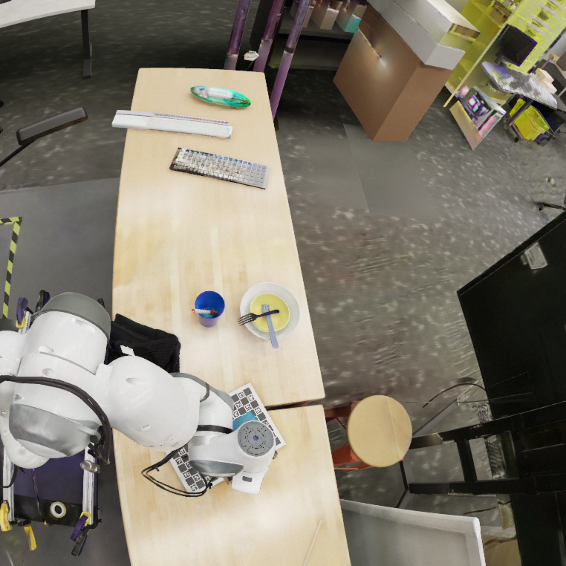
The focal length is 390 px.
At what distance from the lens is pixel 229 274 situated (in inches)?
47.41

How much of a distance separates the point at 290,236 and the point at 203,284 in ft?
1.136

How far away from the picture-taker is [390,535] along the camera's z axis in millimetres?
967

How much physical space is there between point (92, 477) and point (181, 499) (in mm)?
253

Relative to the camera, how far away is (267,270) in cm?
124.2

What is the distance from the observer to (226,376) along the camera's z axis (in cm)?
106.2

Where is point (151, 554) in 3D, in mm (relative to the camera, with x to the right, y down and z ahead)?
(-359, 687, 793)

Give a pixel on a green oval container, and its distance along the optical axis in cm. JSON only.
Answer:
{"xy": [241, 102], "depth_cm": 152.0}

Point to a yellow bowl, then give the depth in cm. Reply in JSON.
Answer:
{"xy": [282, 318], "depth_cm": 114.2}

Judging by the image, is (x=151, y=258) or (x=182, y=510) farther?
(x=151, y=258)

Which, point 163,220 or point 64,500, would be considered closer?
point 64,500

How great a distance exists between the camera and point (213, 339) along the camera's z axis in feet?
3.616

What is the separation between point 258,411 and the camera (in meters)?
1.029

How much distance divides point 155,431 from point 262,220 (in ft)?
3.138

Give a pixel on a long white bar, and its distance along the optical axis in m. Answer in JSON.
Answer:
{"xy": [149, 120], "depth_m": 1.386}

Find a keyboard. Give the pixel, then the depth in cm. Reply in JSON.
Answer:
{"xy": [206, 162], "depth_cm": 137.0}

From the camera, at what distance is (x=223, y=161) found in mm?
1388

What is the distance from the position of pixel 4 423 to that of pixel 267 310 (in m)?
0.768

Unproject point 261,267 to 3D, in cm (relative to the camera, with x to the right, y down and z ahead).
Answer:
(-6.8, -4.9, 124.1)

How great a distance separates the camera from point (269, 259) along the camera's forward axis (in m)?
1.261
